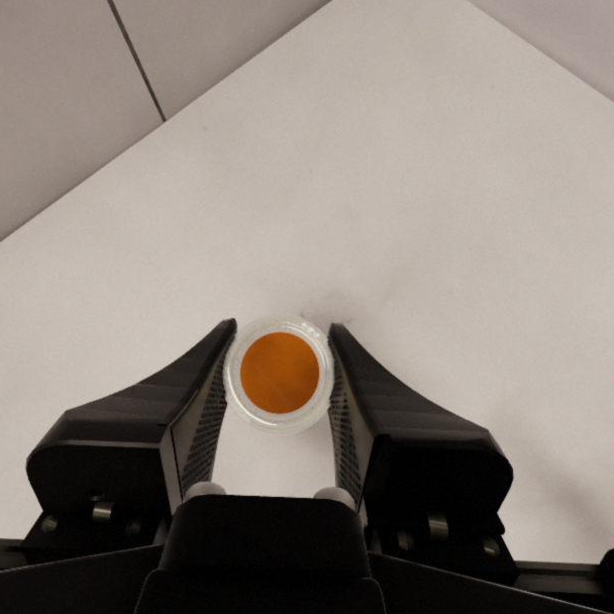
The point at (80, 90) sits 25.4 centimetres from the camera.
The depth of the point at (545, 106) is 38.5 centimetres.
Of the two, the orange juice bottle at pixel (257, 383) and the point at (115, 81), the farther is the point at (115, 81).
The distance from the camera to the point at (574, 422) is 31.3 centimetres.
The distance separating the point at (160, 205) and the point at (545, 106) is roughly 45.7 centimetres.
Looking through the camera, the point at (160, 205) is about 32.2 centimetres away.
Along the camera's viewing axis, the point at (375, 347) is 31.1 centimetres out.
